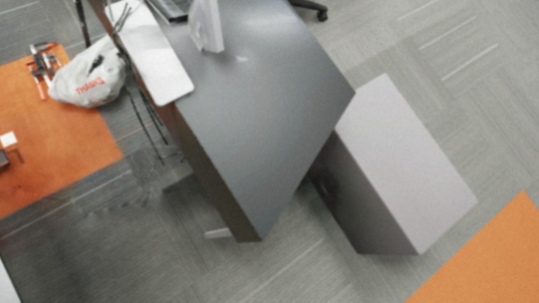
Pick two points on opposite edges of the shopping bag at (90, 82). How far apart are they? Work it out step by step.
Real size ~ 21.9 cm
Endpoints: (74, 58), (104, 103)
Apparent size = sqrt((104 - 74)**2 + (103 - 58)**2) = 54 px
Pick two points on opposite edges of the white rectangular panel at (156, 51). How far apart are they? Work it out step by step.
Real size ~ 11.1 cm
Endpoints: (134, 65), (170, 44)
Apparent size = sqrt((170 - 134)**2 + (65 - 44)**2) = 42 px
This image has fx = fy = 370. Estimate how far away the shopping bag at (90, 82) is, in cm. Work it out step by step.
Distance from the camera = focal length * real size / apparent size = 370 * 21.9 / 54 = 150.1 cm
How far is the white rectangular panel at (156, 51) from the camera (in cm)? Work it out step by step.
Distance from the camera = focal length * real size / apparent size = 370 * 11.1 / 42 = 97.8 cm
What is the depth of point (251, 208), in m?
0.895
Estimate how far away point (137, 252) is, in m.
1.491
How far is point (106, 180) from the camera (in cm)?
155.2
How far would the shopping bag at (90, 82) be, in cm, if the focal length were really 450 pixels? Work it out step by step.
Distance from the camera = focal length * real size / apparent size = 450 * 21.9 / 54 = 182.5 cm
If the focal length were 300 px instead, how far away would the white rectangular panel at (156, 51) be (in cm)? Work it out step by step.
Distance from the camera = focal length * real size / apparent size = 300 * 11.1 / 42 = 79.3 cm
